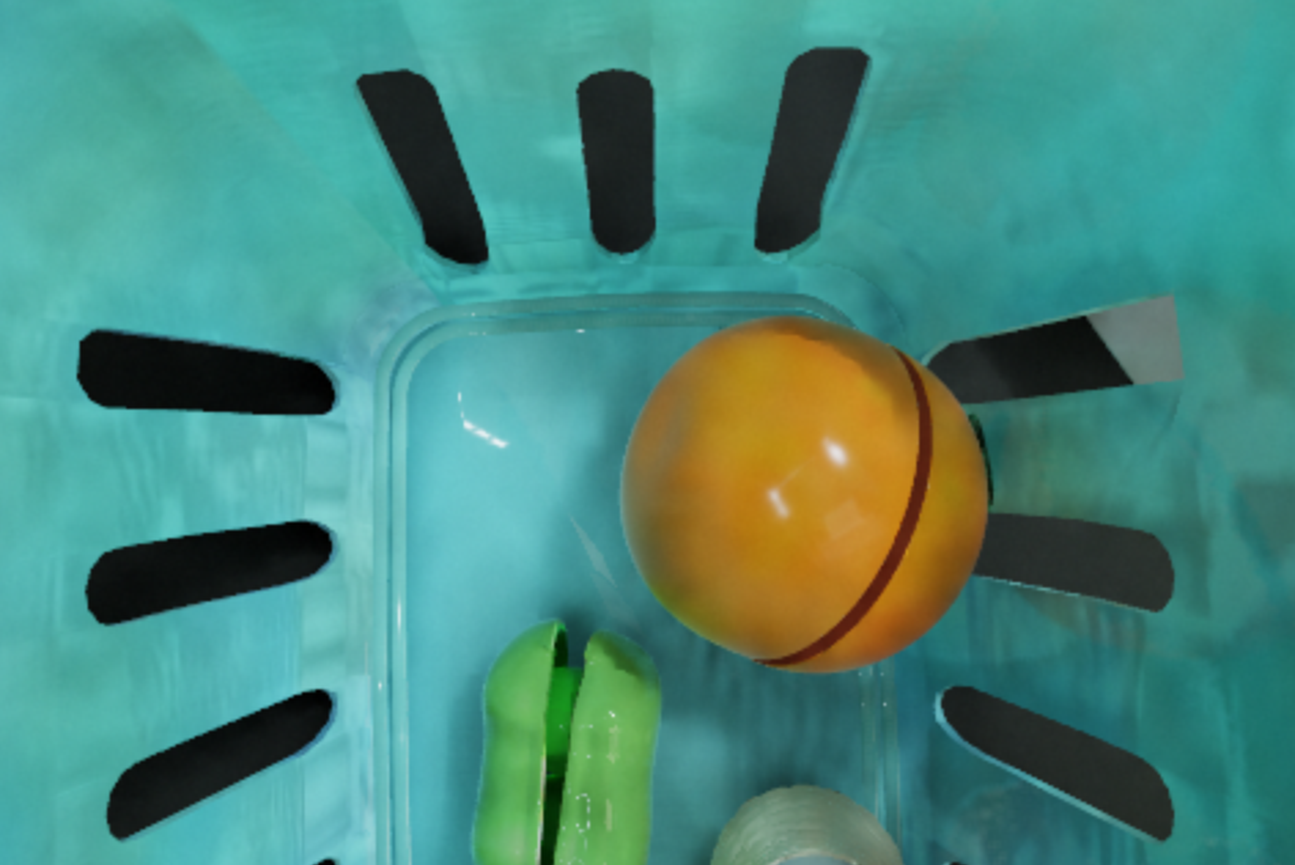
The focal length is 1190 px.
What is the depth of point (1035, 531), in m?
0.234
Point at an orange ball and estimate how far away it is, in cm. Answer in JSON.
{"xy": [794, 495], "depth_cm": 17.7}
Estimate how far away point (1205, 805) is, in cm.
15.0
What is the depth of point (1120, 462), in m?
0.166
